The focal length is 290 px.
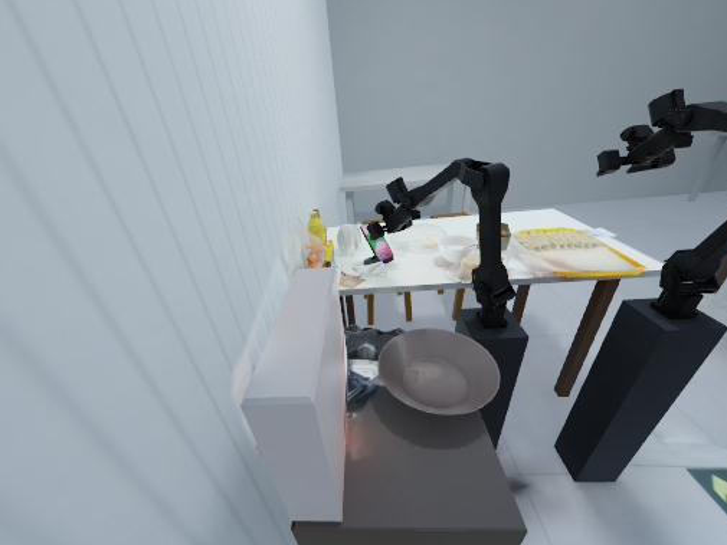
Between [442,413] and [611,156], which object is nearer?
[442,413]

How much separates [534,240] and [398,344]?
33.18 inches

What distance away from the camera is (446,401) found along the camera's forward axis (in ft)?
1.893

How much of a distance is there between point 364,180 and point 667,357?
238.3cm

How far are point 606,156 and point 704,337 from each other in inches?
21.11

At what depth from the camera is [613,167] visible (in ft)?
2.964

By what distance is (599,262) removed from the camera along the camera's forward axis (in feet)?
3.493

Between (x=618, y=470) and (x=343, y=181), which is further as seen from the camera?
(x=343, y=181)

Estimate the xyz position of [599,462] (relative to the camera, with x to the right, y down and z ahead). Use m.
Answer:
(0.836, 0.666, 1.019)

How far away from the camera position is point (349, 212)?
274.6cm

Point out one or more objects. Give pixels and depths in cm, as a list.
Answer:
- yellow tray (556, 262): 108.6 cm
- bowl (451, 388): 60.5 cm

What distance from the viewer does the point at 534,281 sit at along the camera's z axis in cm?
102.0

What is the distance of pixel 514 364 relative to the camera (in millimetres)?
804

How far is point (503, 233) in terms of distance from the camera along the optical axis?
4.090 feet

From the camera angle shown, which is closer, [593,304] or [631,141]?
[631,141]

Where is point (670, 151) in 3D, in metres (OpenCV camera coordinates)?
(0.871, -0.337, 0.900)

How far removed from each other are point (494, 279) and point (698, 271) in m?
0.467

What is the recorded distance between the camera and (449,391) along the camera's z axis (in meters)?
0.599
